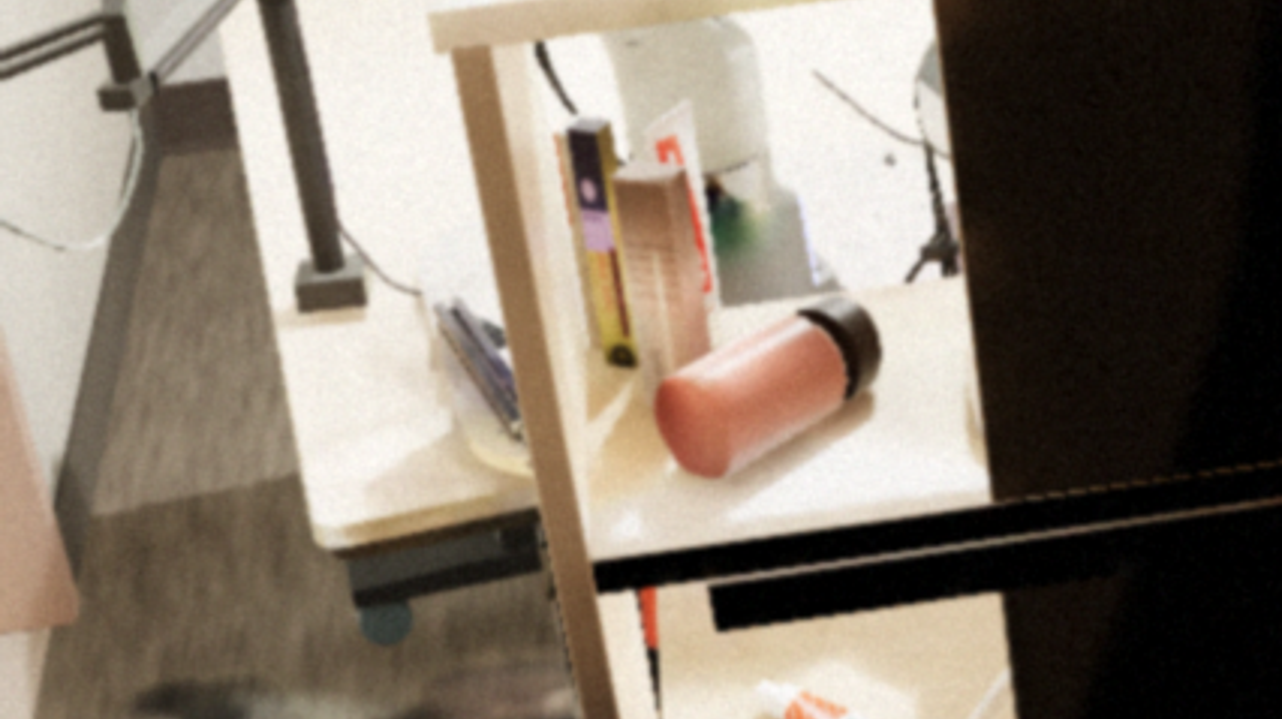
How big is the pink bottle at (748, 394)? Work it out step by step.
Physical span ≈ 12.0 cm
Edge pixels: (666, 444), (872, 321)
Span in pixels = √((872 - 666)² + (444 - 321)²) = 240 px
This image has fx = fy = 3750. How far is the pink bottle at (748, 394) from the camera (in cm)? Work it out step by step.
Depth = focal length × physical span / span in pixels = 3750 × 12.0 / 240 = 187.5 cm
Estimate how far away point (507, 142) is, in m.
1.604
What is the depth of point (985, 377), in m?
1.687
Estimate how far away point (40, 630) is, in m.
4.242
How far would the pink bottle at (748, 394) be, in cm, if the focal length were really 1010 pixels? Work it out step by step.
Depth = focal length × physical span / span in pixels = 1010 × 12.0 / 240 = 50.5 cm
